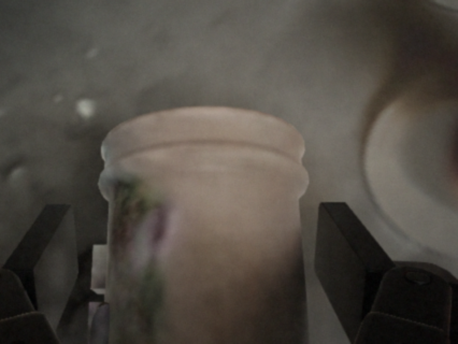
How much left-right adjustment before the fingers are lined up with the point at (x=443, y=259)? Use meters. Digits only. Positive means right.
=> 0.080
State the gripper-frame displacement from the fingertips to the point at (x=234, y=8). Use meters. Digits only. Use signs: + is right and down and forward.
=> 0.016, -0.061, 0.071
How far across, left or right, is the point at (x=118, y=85) from the jaws? Use meters. Digits only. Positive means right.
=> -0.027
how far ahead of the gripper tips is the point at (x=443, y=259) along its axis
Use meters. Digits only.
=> 0.012
To have my jaws aim straight at the point at (x=118, y=85), which way in my camera view: up or down?
=> up
